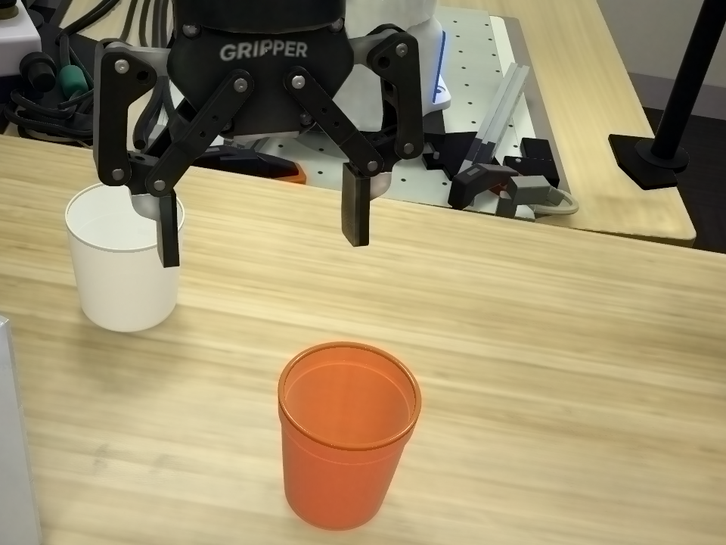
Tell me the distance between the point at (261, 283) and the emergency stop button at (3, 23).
around 18.0 inches
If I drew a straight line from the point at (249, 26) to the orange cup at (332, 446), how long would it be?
around 8.2 inches
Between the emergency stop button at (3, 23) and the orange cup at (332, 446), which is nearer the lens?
the orange cup
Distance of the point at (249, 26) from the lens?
around 15.4 inches
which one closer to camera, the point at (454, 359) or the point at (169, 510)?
the point at (169, 510)
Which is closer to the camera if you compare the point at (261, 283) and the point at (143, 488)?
the point at (143, 488)
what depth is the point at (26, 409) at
around 22.9 inches
